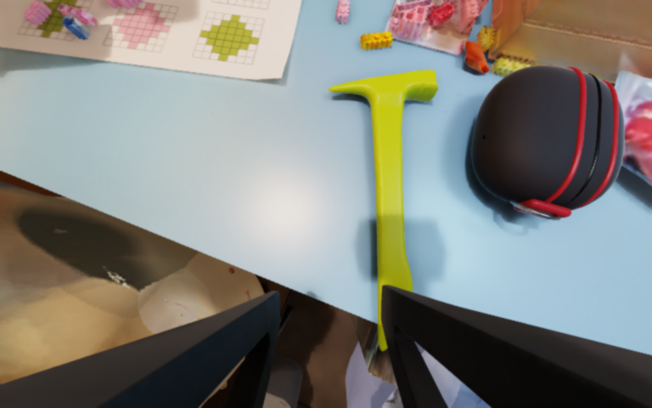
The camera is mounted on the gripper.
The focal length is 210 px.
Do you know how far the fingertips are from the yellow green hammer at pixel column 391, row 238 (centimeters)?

5.4

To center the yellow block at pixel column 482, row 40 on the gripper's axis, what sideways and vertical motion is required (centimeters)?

right 10.8 / up 14.3

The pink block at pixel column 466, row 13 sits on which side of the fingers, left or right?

right

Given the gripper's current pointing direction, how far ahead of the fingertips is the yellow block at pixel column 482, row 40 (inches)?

3.3

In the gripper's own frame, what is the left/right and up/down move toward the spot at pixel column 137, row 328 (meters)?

left 0.122 / down 0.048

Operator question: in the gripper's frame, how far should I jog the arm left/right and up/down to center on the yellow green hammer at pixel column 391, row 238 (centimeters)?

right 3.5 / up 1.4

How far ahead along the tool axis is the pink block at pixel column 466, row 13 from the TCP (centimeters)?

8.4

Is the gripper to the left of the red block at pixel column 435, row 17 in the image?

yes

